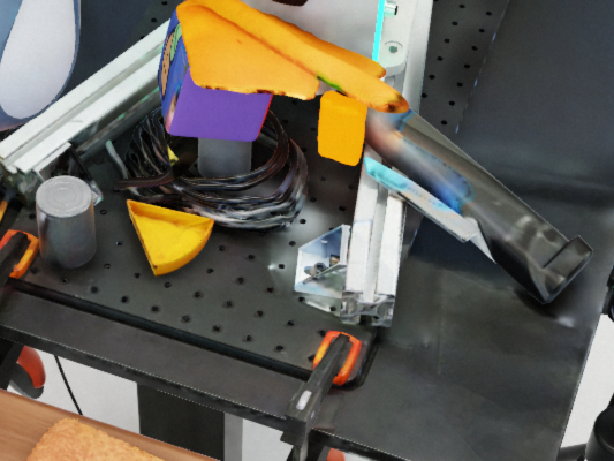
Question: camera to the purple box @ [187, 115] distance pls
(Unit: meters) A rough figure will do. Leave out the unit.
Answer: 1.2

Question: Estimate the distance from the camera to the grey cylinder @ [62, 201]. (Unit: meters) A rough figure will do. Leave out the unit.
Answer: 1.2

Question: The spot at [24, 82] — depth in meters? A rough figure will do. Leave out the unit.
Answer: 0.8

